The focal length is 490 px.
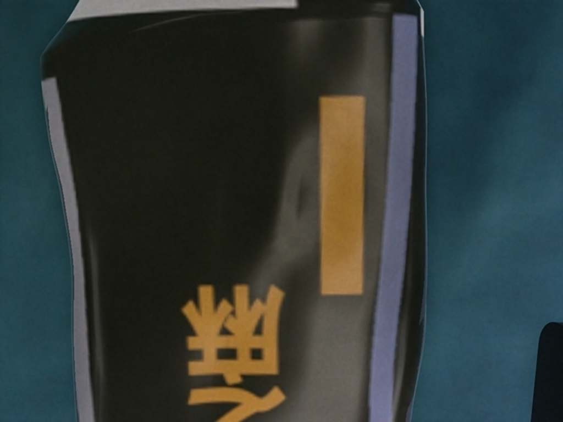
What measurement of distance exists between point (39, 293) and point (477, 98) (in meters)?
0.101

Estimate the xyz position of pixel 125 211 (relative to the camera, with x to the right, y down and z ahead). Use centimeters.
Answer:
(-2.1, 0.0, 6.5)

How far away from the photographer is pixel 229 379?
0.070 meters

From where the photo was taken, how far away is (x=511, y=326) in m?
0.108

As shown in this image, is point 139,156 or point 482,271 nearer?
point 139,156

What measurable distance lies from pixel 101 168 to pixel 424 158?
0.141 ft

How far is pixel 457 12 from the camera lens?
0.320 ft

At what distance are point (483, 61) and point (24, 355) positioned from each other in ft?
0.380

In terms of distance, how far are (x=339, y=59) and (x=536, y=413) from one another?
0.058m

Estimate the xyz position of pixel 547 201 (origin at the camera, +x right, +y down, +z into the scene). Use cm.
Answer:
(5.6, -0.2, 10.4)

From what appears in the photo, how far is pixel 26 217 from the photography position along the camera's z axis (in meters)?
0.105

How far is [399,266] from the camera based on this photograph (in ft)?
0.219

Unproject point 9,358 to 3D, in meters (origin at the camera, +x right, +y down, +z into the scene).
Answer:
(-0.060, 0.033, 0.110)

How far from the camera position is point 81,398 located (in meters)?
0.073

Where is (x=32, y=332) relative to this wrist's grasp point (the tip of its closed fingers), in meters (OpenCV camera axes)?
(-0.052, 0.002, 0.033)

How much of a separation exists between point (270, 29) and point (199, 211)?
2.5 cm

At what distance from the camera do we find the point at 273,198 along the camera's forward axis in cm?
6.4

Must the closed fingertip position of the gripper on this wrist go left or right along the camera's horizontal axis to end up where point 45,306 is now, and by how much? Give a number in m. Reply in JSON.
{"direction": "left", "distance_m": 0.049}

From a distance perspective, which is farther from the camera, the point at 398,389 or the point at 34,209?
the point at 34,209

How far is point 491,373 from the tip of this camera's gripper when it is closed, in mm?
61

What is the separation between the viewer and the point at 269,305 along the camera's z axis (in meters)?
0.067

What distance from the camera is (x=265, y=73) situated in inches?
2.44

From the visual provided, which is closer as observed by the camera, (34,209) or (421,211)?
(421,211)

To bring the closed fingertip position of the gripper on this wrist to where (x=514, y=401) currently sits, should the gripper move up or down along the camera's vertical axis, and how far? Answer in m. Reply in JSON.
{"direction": "down", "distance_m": 0.018}

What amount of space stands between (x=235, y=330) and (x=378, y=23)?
44 mm
